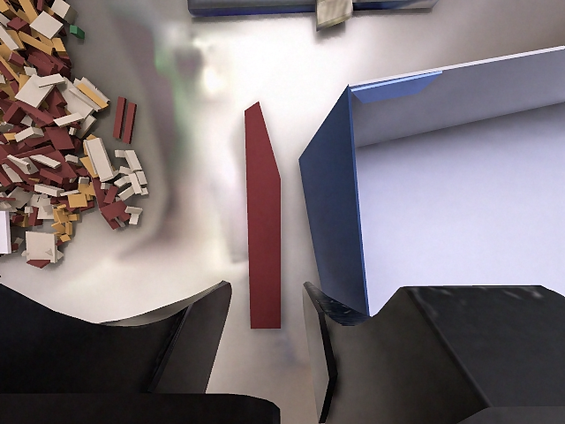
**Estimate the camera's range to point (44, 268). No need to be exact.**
About 17 cm.

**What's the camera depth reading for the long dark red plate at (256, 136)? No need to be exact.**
About 16 cm.

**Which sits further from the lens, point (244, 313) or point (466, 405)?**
Point (244, 313).

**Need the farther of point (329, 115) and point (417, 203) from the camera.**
Point (417, 203).

